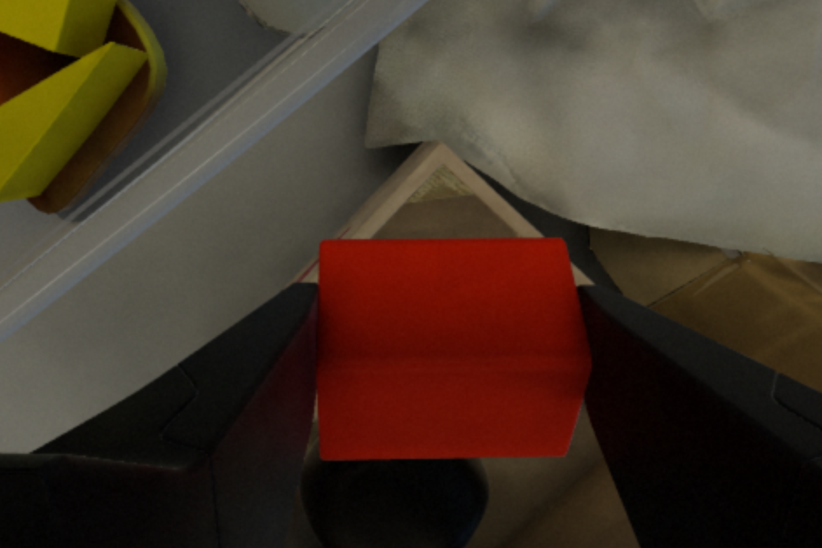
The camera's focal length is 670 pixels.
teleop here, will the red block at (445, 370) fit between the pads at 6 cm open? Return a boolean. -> true
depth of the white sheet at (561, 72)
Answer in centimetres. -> 18.4
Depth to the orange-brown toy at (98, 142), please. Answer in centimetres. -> 23.0
